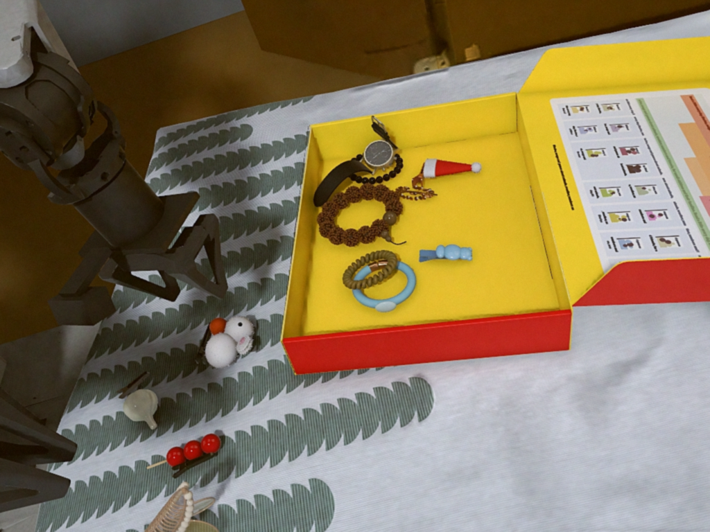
<question>Now find how far the white rabbit hair clip located at [234, 337] is from the red santa hat hair clip located at [435, 167].</question>
<answer>About 12.2 inches apart.</answer>
<question>Now find how far the red candied fruit hair clip located at [179, 457] is from the black strap wristwatch located at [372, 158].</question>
<answer>About 16.6 inches apart.</answer>
<question>Now find how far point [618, 264] is from the brown beaded bracelet located at [326, 217].</question>
<answer>About 13.5 inches apart.</answer>
<question>Now find how far the light blue bangle located at [390, 302] is from point [343, 166].</question>
<answer>About 8.3 inches apart.</answer>
